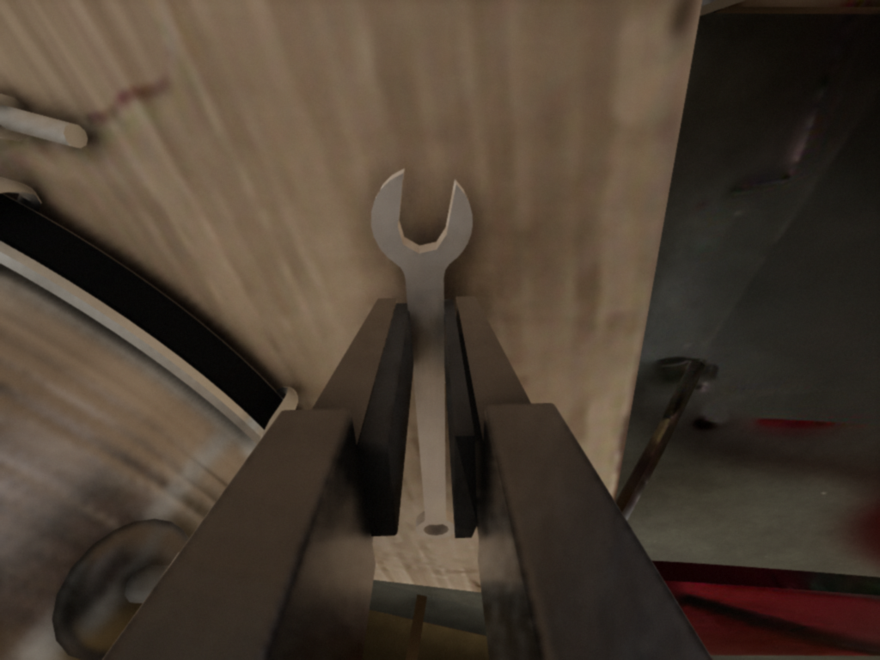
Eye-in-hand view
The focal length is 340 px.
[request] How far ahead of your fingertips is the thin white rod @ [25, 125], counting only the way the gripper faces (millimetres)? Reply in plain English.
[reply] Along the gripper's pointing direction, the thin white rod @ [25, 125] lies ahead of the fingertips by 16 mm.
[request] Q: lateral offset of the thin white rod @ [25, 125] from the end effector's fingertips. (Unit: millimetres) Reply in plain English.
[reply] The arm's lateral step to align the jaws with the thin white rod @ [25, 125] is 84 mm to the left.
